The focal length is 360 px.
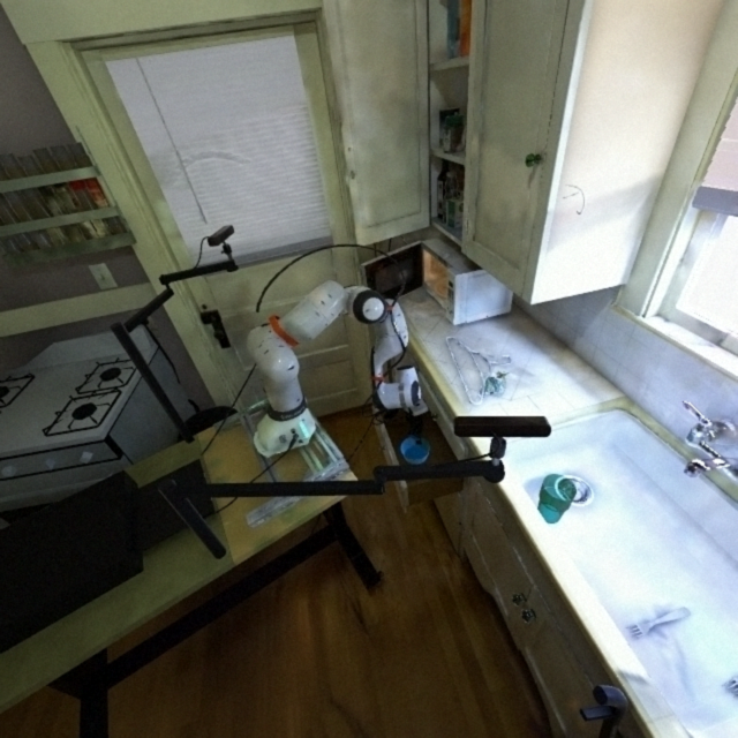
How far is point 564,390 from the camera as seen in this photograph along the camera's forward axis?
4.112 feet

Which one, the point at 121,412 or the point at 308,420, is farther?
the point at 121,412

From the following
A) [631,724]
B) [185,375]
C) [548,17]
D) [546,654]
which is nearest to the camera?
[631,724]

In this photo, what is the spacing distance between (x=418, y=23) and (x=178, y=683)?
2703mm

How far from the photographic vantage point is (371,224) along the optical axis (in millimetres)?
1606

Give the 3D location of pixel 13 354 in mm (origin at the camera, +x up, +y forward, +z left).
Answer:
(69, 1710, 1695)

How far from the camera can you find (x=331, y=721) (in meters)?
1.317

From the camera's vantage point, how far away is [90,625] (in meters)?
0.937

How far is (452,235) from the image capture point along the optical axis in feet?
5.115

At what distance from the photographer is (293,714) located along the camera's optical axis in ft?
4.412

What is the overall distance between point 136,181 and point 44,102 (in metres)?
0.328

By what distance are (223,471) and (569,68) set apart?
57.38 inches

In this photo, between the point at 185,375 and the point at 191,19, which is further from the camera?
the point at 185,375

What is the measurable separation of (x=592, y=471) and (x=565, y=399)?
251 millimetres

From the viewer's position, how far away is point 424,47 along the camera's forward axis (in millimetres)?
1344

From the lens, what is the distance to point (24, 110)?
124.6cm

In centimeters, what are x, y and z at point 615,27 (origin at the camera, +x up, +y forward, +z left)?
(67.9, 71.3, -48.9)
